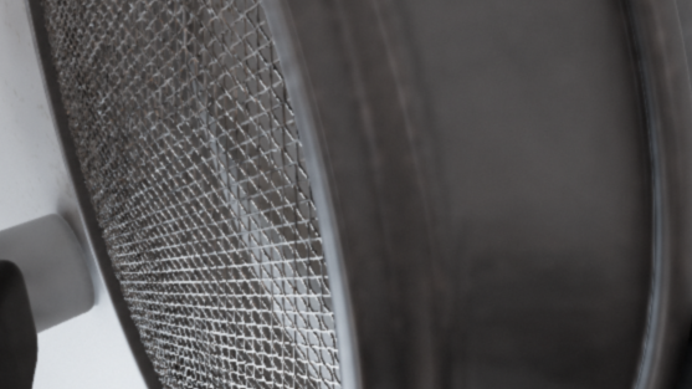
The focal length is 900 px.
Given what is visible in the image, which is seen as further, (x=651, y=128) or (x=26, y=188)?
(x=26, y=188)

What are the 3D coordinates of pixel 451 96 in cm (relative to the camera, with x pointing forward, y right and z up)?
(10.4, 1.2, 1.1)

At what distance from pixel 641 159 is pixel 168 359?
0.472ft

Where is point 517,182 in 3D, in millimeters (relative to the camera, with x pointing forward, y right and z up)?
(109, 20, 2)

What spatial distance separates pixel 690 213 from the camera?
0.12 meters

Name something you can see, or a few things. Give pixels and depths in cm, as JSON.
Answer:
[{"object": "silver metal sieve", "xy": [500, 310], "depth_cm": 11.3}]

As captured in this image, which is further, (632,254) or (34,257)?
(34,257)

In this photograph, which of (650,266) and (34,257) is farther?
(34,257)

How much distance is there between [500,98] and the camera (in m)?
0.11

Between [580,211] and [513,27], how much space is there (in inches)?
0.98

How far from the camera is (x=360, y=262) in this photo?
0.342 ft

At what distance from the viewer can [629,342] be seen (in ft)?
0.42

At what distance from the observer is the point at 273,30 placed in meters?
0.10

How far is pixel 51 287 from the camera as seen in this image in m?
0.49

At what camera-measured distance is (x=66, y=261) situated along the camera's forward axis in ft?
1.64

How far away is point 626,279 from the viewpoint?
122 millimetres
